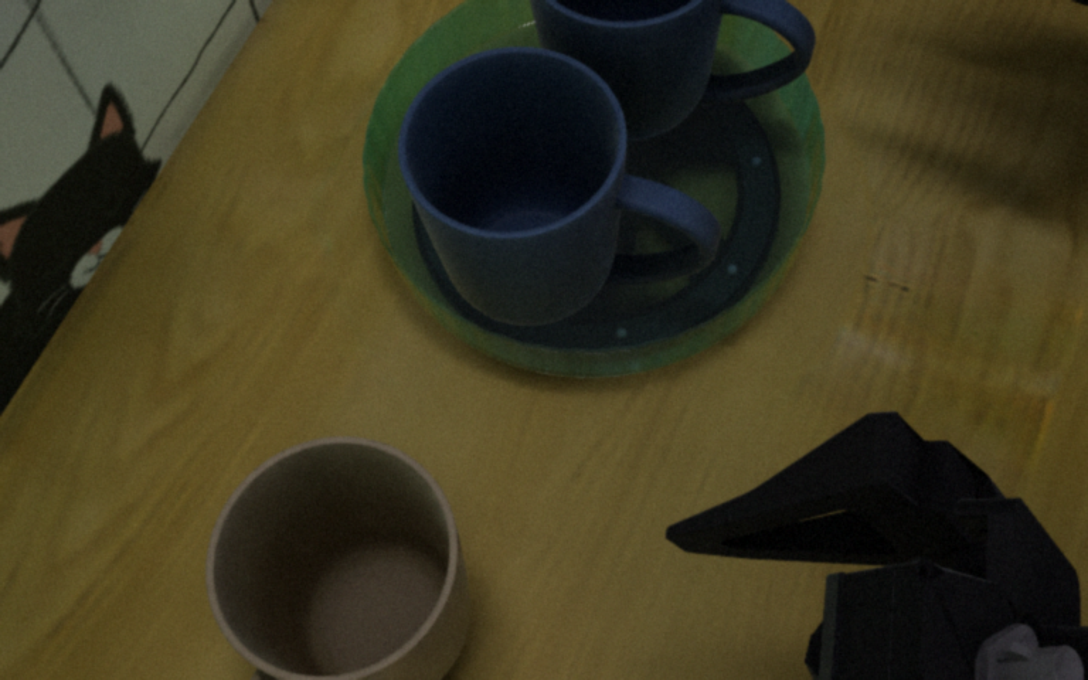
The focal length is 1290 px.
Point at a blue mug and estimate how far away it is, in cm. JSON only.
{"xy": [516, 165], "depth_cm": 57.6}
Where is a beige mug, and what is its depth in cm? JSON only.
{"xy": [336, 590], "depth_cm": 54.0}
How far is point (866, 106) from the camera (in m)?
0.629
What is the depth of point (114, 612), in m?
0.547
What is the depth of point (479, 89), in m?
0.529
